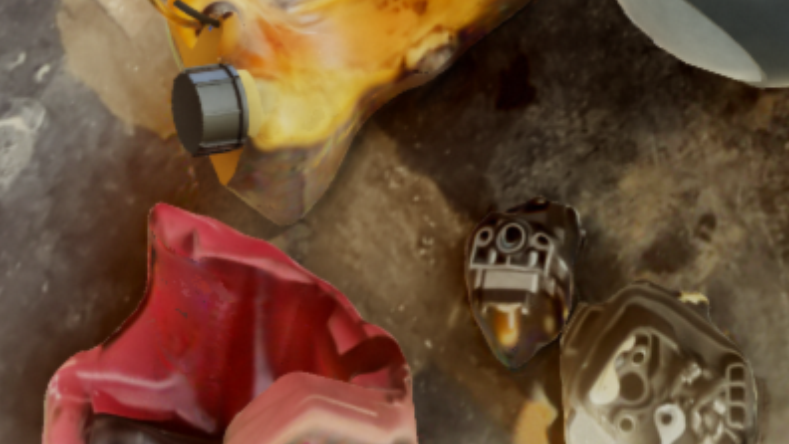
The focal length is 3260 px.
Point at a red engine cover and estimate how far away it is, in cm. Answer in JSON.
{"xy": [208, 427], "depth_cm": 176.6}
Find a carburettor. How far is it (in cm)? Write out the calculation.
Location: (521, 315)
Opposite edges: (504, 364), (530, 197)
Size in the image = √((530 - 504)² + (364 - 197)²) = 169 px
Real size ≈ 8.9 cm
Depth = focal length · real size / size in the image = 3260 · 8.9 / 169 = 171.7 cm
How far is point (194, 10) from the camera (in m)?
1.74
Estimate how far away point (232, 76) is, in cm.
173.3
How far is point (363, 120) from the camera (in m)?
1.82
